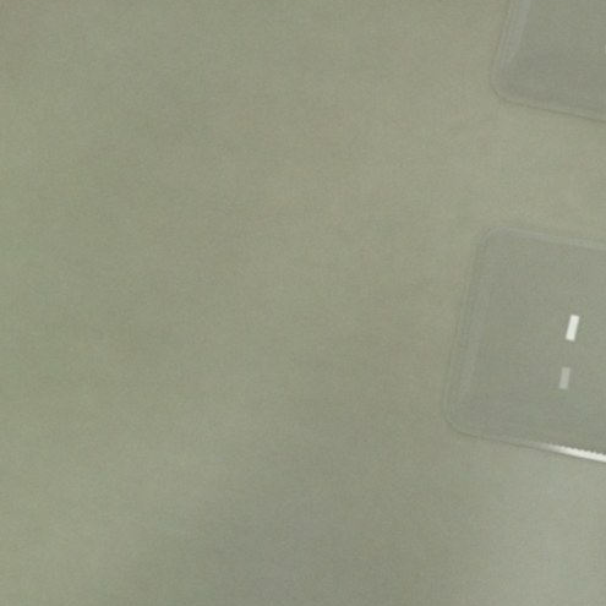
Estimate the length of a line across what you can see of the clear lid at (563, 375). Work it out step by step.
Real span ≈ 7.0 cm
Edges: (551, 450), (587, 236)
Span in pixels = √((587 − 551)² + (450 − 236)²) = 217 px
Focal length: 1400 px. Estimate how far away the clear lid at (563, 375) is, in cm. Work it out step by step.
Depth = focal length × real span / span in pixels = 1400 × 7.0 / 217 = 45.2 cm
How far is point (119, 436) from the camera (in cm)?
46.5
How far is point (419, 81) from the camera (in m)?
0.49
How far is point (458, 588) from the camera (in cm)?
43.5
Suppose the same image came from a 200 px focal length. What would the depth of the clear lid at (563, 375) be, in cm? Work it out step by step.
Depth = focal length × real span / span in pixels = 200 × 7.0 / 217 = 6.5 cm
